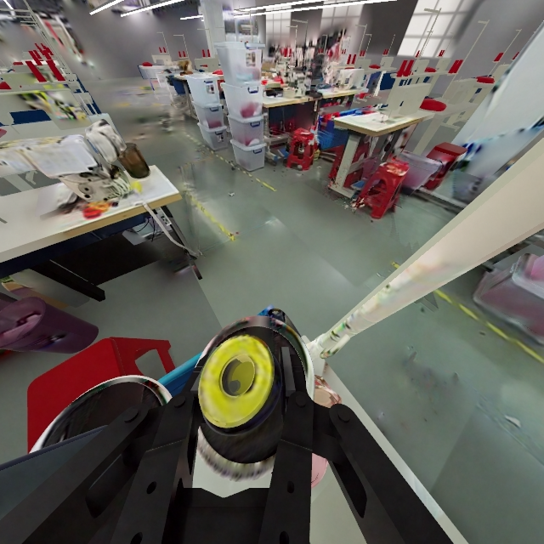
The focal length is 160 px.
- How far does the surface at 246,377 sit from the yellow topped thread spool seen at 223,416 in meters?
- 0.029 m
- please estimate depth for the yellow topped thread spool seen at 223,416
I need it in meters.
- 0.066 m
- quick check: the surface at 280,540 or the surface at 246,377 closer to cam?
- the surface at 280,540
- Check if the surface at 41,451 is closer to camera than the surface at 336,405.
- nope
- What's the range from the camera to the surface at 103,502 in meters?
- 0.061 m
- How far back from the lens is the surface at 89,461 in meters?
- 0.057 m
